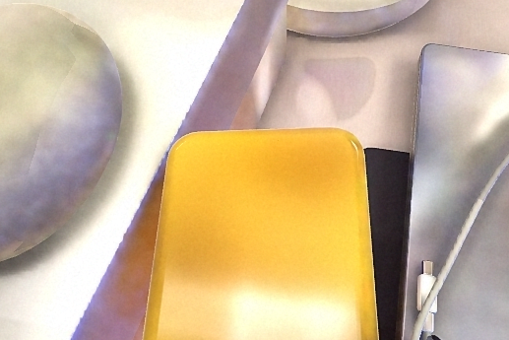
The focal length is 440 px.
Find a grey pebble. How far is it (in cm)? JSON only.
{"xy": [17, 87], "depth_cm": 11.8}
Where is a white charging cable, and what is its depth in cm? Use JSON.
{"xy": [429, 287], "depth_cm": 21.1}
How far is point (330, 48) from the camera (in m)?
0.314
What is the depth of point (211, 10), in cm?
17.6
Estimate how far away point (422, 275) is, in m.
0.214
